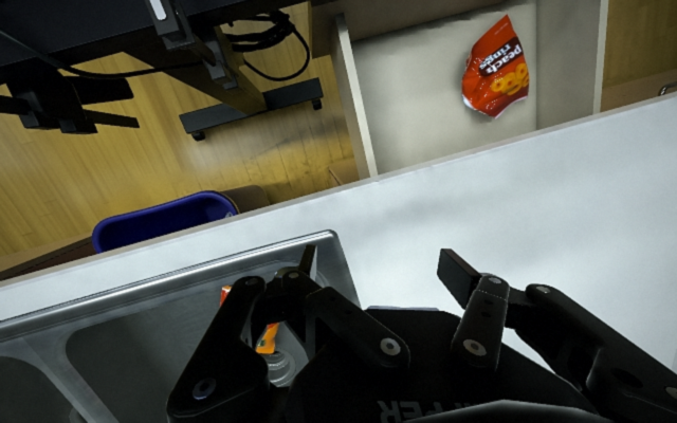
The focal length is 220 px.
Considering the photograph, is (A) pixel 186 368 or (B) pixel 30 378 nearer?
(A) pixel 186 368

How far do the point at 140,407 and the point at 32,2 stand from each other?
21.36 inches

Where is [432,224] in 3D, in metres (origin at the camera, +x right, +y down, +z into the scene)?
(0.124, 0.017, 0.296)

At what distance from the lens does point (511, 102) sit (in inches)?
16.02

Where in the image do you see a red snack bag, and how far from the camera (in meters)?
(494, 52), 0.368 meters

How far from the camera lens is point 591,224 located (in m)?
0.323

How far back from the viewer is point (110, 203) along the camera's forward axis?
1.050 metres

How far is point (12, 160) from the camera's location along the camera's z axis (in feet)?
3.154

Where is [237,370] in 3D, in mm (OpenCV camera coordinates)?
(-29, 45, 63)

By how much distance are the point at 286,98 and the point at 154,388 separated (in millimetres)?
947

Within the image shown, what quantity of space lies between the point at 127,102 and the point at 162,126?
0.152m

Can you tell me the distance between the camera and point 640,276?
361 mm

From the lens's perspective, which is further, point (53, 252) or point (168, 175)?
point (168, 175)

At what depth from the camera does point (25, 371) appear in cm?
42.9

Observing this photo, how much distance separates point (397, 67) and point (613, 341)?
1.412ft

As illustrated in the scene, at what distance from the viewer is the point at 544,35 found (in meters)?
0.387

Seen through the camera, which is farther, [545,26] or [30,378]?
[30,378]

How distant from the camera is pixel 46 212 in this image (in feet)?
3.380
